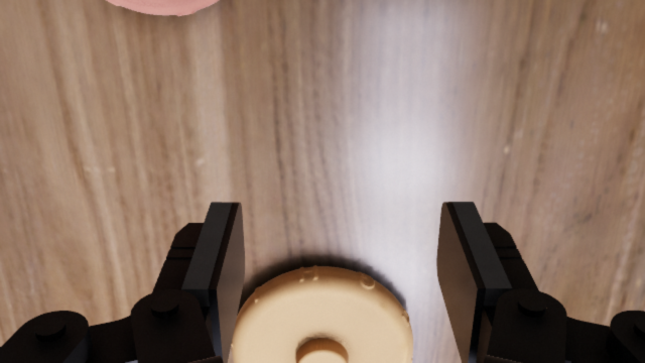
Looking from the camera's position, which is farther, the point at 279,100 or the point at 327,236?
the point at 327,236

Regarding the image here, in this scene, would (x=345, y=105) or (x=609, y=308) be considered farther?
(x=609, y=308)

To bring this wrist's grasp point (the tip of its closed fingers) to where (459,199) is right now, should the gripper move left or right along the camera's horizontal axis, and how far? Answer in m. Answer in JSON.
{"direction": "right", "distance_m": 0.060}

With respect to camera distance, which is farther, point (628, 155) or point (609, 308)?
point (609, 308)

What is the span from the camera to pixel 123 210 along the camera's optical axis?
0.32m

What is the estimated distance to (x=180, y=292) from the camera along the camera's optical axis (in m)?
0.12

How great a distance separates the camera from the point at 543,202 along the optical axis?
12.49 inches

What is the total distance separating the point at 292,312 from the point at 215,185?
7.2 centimetres

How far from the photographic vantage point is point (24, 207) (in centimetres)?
31.8

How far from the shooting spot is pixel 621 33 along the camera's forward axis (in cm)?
28.1

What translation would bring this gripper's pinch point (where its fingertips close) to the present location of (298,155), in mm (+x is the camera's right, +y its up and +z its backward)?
(-16, 27, -147)

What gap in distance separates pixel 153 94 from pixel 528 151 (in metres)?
0.17

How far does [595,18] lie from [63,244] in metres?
0.27

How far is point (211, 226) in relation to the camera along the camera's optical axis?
14.5 centimetres

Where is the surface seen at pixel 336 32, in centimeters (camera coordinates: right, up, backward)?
(0.6, 6.3, -28.1)

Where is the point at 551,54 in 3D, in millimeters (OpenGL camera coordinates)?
(98, 54, -285)

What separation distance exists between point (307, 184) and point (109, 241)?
103mm

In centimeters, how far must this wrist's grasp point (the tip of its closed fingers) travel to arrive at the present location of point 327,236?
16.7

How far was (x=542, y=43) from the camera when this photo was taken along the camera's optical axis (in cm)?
28.3

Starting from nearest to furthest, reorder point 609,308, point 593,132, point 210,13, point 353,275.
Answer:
point 210,13, point 593,132, point 353,275, point 609,308

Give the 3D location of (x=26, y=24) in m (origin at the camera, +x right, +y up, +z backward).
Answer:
(-0.124, 0.066, -0.279)

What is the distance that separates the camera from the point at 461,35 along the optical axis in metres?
0.28

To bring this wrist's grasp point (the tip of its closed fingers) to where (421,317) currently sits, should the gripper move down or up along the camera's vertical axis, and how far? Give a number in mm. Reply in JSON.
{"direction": "down", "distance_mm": 56}

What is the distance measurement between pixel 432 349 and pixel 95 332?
0.27 m

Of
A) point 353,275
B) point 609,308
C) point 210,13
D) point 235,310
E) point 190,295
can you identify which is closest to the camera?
point 190,295

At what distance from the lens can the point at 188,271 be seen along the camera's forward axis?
0.426 feet

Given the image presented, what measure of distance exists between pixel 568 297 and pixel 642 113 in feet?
0.34
